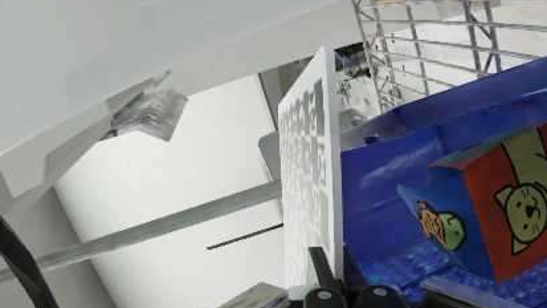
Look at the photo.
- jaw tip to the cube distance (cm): 12.0
